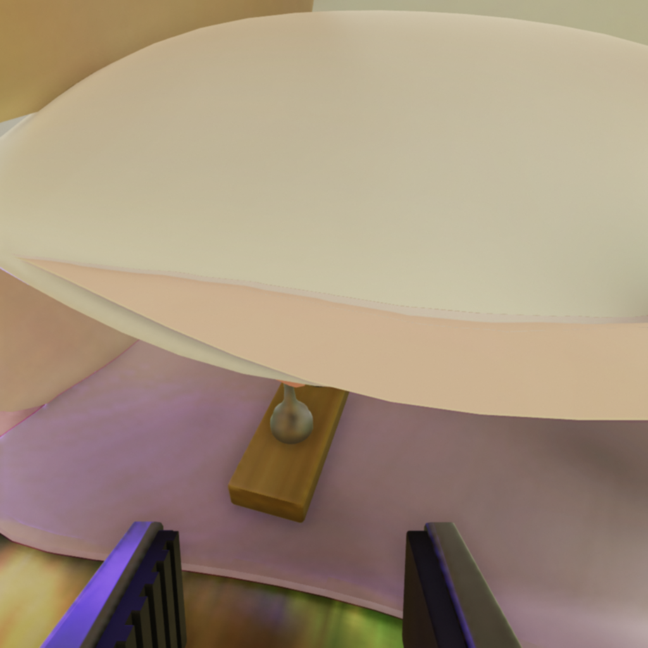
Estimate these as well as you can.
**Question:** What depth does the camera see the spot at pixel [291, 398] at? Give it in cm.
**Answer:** 10.8 centimetres.

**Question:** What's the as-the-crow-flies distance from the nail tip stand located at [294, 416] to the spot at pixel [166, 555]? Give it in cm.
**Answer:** 4.8 centimetres.

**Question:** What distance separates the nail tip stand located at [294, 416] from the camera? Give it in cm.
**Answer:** 11.0 centimetres.

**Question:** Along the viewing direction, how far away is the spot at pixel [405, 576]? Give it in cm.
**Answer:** 7.1 centimetres.

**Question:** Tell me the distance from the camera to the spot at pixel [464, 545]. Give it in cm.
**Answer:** 6.6 centimetres.

